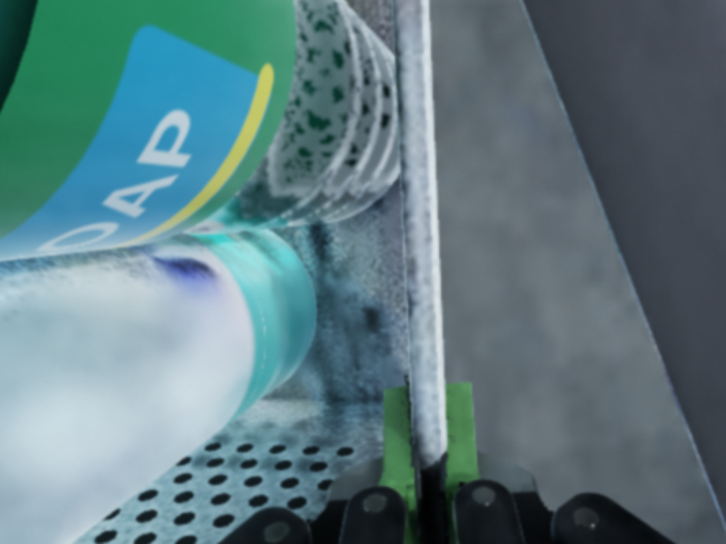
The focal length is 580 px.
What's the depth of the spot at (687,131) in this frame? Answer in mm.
222 millimeters

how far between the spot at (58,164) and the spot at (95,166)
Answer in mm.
6 millimeters

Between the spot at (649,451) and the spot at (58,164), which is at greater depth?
the spot at (649,451)

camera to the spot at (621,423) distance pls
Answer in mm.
419 millimeters

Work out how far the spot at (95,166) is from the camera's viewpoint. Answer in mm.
74 millimeters

